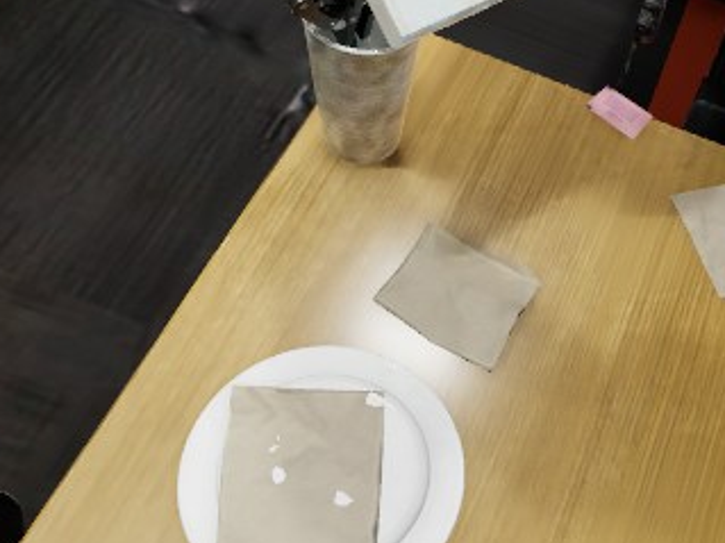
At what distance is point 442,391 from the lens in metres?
0.737

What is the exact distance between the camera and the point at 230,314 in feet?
2.525

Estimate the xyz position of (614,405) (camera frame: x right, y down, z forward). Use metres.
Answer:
(0.186, 0.099, 0.731)

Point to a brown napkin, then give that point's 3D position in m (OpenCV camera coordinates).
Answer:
(262,523), at (-0.061, 0.162, 0.677)

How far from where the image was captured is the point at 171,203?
5.791 feet

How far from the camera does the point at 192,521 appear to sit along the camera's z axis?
688mm

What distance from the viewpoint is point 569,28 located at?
1.995 meters

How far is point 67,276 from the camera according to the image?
5.552ft

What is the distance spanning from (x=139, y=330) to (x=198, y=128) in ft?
1.318

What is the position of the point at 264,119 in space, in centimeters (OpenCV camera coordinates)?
(-16.8, -27.2, 186.1)

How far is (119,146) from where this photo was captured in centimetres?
182.5

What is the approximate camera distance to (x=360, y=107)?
0.768 meters
